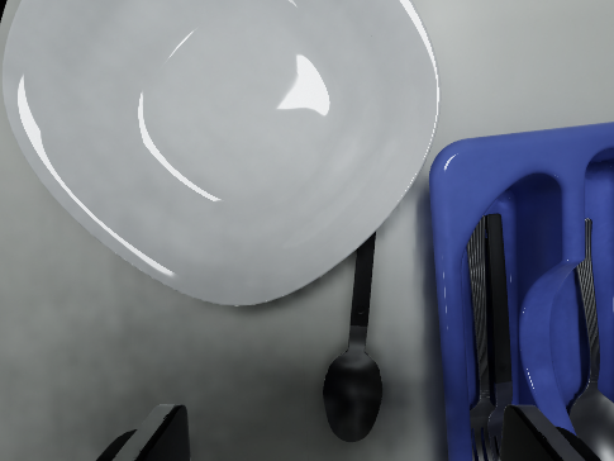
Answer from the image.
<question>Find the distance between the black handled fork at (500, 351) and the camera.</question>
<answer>Looks like 8.2 in.</answer>
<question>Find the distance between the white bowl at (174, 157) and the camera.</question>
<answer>Looks like 8.6 in.</answer>
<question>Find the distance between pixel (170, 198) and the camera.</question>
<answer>Looks like 8.4 in.</answer>
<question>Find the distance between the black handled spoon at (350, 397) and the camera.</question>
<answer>Looks like 9.0 in.</answer>
